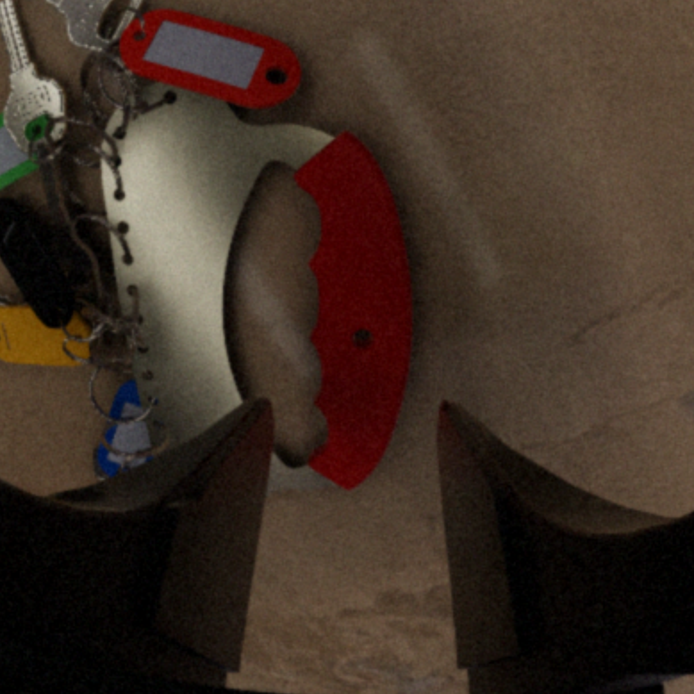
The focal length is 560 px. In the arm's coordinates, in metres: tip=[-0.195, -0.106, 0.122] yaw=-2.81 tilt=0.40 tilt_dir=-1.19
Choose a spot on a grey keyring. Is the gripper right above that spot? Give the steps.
Grey keyring: pixel (175, 197)
Going straight down, the gripper lands at: (357, 346)
Offset right in the image ≈ -0.051 m
Offset up in the image ≈ 0.045 m
Image right, in the arm's axes = (cos(yaw), sin(yaw)) = (cos(-2.81), sin(-2.81)) = (-0.946, -0.326)
Image up, in the arm's axes = (-sin(yaw), cos(yaw)) = (0.326, -0.946)
Move = offset right × image right + offset up × image up = -0.051 × (-0.946, -0.326) + 0.045 × (0.326, -0.946) = (0.063, -0.026) m
Target = tip + move = (-0.195, -0.106) + (0.063, -0.026) = (-0.132, -0.132) m
Length of the move = √(0.063² + (-0.026)²) = 0.068 m
Lined up (within 0.02 m)? 0.068 ≥ 0.02, so no
